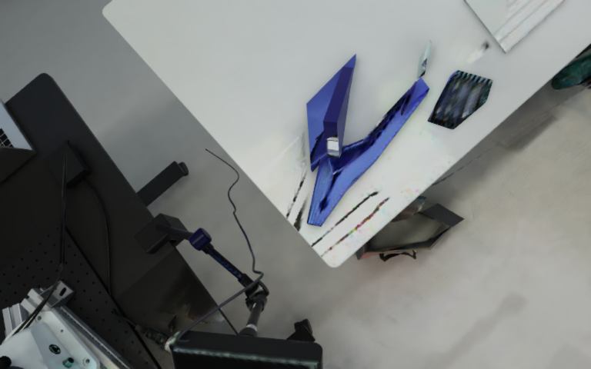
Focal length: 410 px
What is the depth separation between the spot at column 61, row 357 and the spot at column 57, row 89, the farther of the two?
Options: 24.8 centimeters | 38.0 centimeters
24.8 centimeters
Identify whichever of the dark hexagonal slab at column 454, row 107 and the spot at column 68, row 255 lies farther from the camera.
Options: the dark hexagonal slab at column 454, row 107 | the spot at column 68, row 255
the spot at column 68, row 255
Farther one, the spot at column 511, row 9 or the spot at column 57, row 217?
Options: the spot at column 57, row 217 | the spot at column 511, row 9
the spot at column 57, row 217
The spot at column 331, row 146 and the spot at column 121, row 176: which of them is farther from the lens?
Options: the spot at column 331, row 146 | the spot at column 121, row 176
the spot at column 121, row 176
